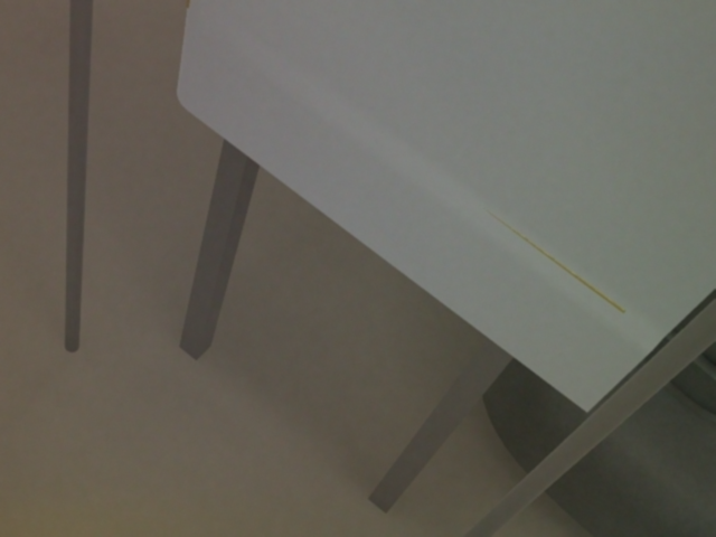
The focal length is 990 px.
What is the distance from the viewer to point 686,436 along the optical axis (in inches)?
55.51

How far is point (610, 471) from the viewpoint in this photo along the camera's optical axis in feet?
4.585

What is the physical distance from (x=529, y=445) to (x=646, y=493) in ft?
0.618

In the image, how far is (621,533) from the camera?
145.6 cm

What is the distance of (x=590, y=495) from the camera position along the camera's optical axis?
1446 millimetres

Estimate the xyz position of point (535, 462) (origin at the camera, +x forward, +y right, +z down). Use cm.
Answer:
(150.5, 27.1, 29.7)

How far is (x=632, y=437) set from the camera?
54.89 inches

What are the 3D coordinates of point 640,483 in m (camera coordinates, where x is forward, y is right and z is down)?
(1.383, 0.396, 0.302)

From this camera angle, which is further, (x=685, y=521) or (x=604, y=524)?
(x=604, y=524)

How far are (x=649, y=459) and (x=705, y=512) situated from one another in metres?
0.104

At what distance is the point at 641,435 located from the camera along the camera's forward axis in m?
1.397

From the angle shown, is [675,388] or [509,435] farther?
[509,435]

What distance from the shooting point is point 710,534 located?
137.5 centimetres

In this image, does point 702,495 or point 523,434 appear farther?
point 523,434

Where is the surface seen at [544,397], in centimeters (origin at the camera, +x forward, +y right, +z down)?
(143.3, 27.1, 18.8)

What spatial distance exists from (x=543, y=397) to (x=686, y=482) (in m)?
0.227

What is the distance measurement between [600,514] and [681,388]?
8.71 inches

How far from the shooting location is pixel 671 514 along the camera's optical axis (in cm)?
137.7

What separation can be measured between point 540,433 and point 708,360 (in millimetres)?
260

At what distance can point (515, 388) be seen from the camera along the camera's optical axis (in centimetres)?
147.8

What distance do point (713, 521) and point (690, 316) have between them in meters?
0.288
